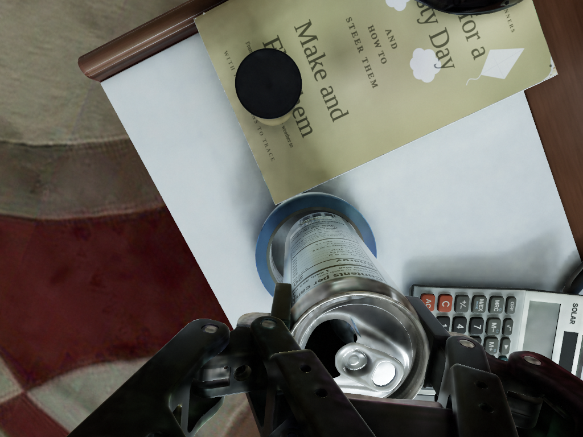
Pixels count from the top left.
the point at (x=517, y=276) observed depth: 302mm
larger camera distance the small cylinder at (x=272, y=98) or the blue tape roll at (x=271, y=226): The blue tape roll
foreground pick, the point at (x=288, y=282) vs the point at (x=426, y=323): The point at (x=426, y=323)
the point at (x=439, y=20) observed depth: 235mm
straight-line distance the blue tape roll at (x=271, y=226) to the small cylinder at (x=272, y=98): 119mm
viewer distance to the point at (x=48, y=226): 693mm
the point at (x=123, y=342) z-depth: 741mm
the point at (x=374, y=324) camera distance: 129mm
